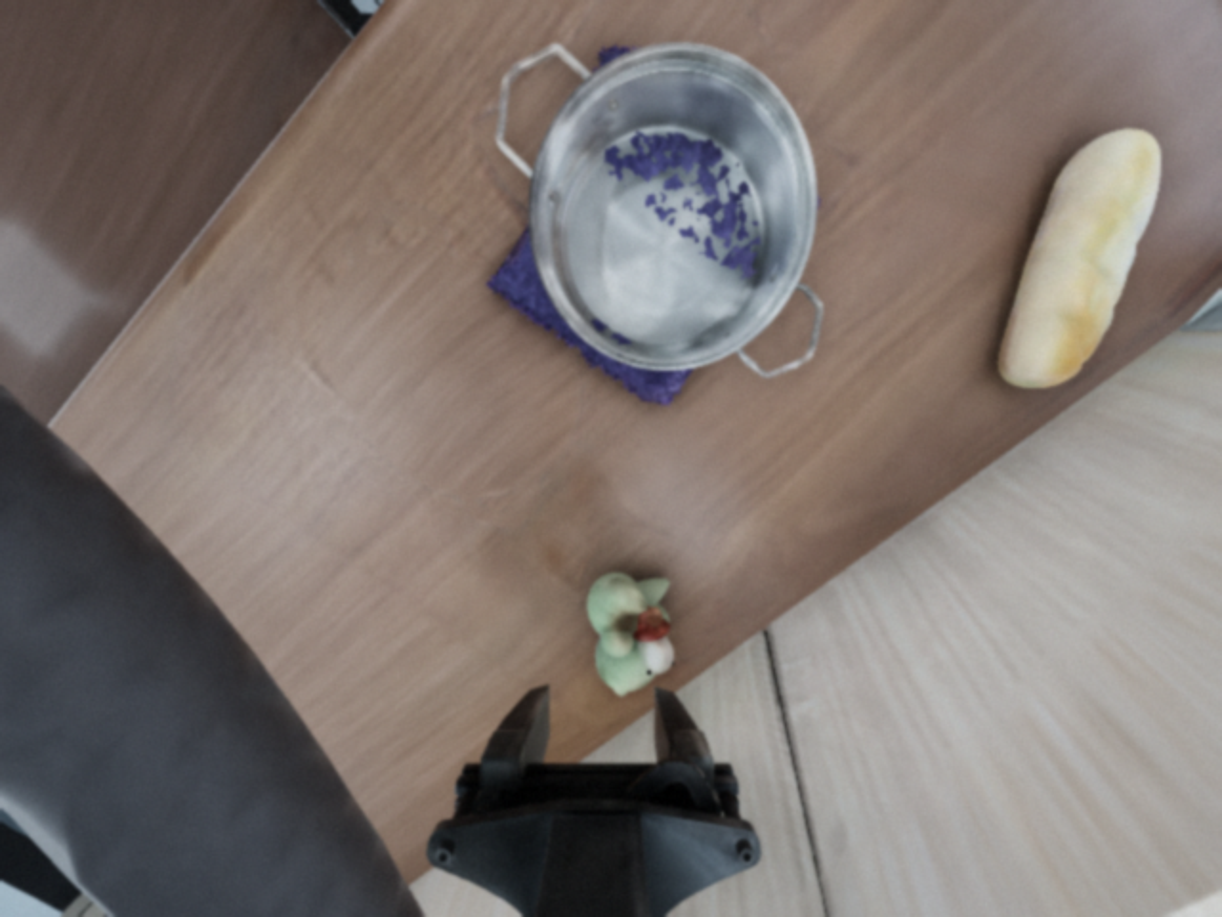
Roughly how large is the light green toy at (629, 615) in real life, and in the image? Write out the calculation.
Real span ≈ 6.0 cm
Opposite edges: (627, 575), (634, 689)
Span in pixels = √((634 − 627)² + (689 − 575)²) = 114 px
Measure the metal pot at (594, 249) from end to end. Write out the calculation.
Real span ≈ 10.4 cm
Opposite edges: (529, 213), (816, 208)
Span in pixels = √((816 − 529)² + (213 − 208)²) = 287 px
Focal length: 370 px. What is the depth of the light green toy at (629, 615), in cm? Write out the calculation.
Distance = focal length × real span / span in pixels = 370 × 6.0 / 114 = 19.5 cm
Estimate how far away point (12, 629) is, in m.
0.012
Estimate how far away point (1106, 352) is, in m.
0.188
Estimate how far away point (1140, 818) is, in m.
0.098
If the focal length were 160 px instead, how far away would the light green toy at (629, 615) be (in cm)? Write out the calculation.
Distance = focal length × real span / span in pixels = 160 × 6.0 / 114 = 8.4 cm
